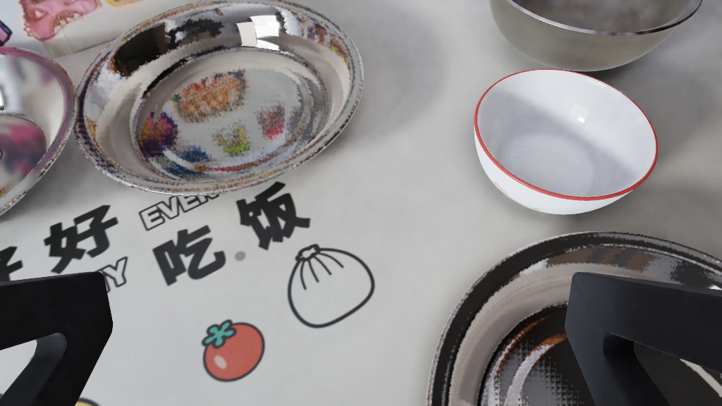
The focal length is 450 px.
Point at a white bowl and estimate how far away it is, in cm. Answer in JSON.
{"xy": [530, 142], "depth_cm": 25.1}
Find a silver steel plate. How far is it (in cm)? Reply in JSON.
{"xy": [263, 84], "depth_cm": 28.6}
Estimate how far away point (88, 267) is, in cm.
21.9
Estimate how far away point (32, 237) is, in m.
0.23
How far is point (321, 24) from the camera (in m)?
0.28
